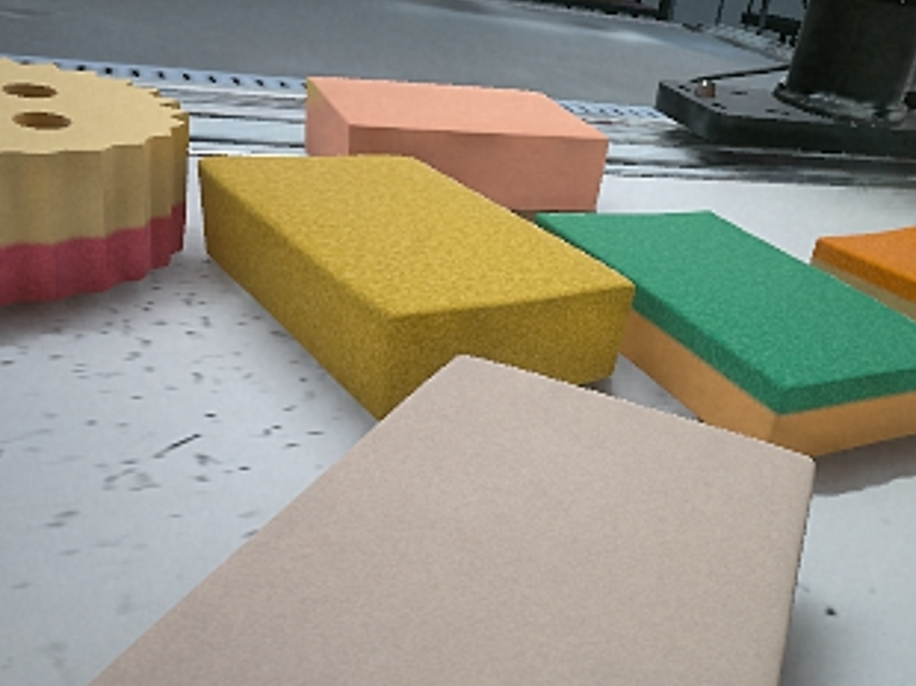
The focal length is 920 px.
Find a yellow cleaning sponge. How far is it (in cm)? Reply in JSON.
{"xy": [491, 282], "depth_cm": 20.8}
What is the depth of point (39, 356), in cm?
20.1
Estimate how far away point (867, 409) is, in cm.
21.7
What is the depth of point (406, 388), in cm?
19.5
